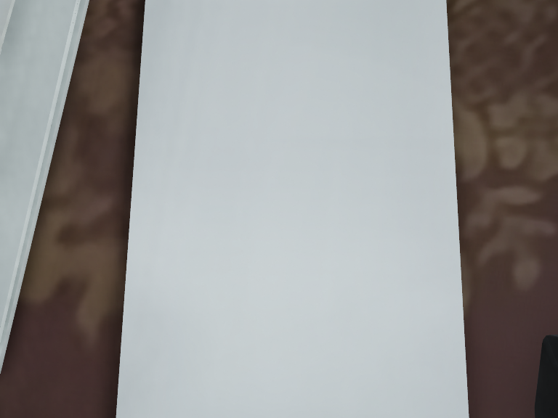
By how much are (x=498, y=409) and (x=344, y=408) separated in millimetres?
39

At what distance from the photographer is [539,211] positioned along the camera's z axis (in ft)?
0.585

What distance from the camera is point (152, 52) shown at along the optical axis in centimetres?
18.7

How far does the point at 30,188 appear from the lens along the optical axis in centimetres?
17.3

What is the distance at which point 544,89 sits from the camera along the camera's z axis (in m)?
0.187

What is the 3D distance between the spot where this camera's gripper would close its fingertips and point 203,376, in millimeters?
66

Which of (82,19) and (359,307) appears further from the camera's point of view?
(82,19)

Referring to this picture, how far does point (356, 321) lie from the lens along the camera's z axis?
0.552 feet

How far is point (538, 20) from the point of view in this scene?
0.631ft

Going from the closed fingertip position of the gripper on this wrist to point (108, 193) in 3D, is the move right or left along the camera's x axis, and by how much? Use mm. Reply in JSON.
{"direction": "left", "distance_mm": 41}

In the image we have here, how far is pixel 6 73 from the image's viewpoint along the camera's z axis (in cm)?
18.1

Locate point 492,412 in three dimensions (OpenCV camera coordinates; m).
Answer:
(0.053, 0.051, 0.165)

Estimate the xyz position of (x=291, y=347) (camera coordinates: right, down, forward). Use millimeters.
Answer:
(3, 35, 167)

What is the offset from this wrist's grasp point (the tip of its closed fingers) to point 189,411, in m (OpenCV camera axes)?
(-0.017, 0.024, 0.061)

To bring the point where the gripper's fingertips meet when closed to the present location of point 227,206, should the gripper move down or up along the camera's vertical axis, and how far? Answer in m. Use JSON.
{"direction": "up", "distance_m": 0.026}

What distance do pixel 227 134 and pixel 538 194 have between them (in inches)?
3.38

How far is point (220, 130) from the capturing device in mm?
181

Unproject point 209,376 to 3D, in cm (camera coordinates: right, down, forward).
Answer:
(-1.7, 4.2, 16.5)

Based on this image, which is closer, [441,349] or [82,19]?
[441,349]

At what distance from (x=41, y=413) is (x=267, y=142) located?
0.090 meters

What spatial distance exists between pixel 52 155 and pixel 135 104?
0.027 meters

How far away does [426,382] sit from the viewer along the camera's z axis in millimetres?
165

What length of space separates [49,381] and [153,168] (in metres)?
0.061

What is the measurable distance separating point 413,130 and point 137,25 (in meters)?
0.084
